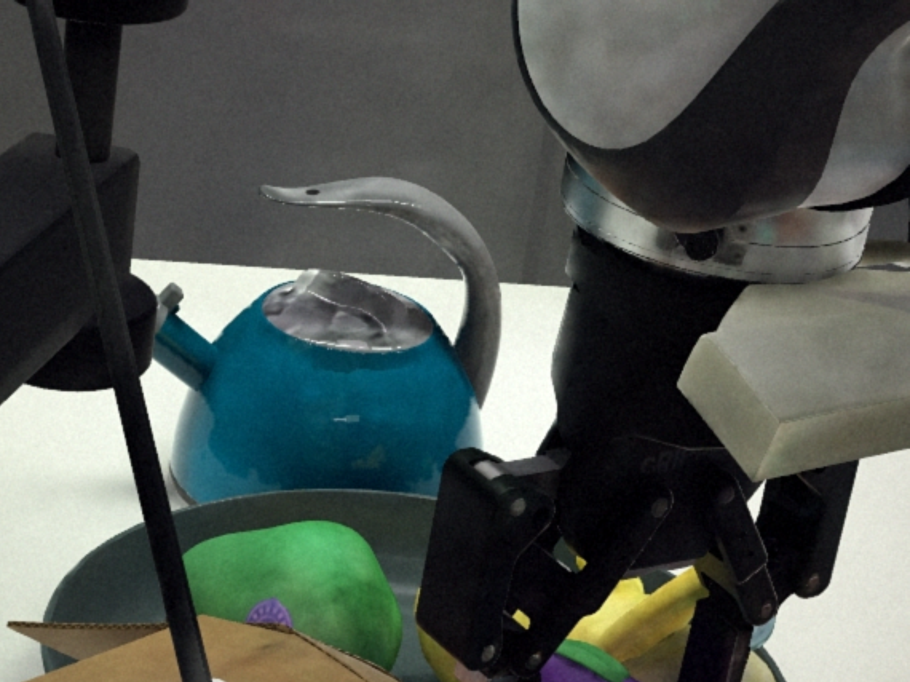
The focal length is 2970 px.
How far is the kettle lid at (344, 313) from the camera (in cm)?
120.7
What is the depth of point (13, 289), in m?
0.477
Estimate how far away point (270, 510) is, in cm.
107.5
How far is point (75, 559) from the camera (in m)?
1.091
